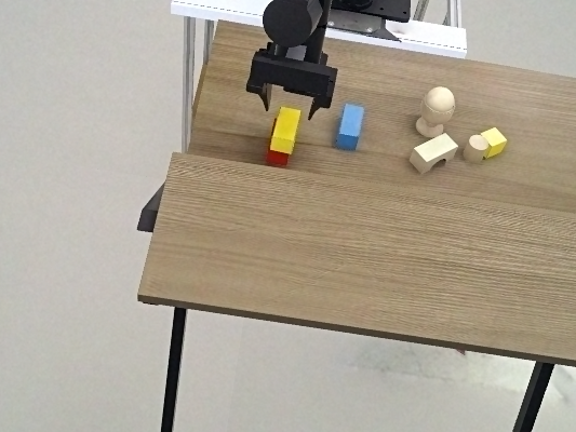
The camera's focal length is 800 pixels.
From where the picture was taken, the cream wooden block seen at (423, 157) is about 1.14 m away.
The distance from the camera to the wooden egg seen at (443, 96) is 1.15 m.
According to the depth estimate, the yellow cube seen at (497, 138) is 1.18 m from the camera.
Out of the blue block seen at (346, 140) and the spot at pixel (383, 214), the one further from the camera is the blue block seen at (346, 140).
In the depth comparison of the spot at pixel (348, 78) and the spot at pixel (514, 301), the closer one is the spot at pixel (514, 301).
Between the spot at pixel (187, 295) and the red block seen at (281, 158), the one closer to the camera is the spot at pixel (187, 295).
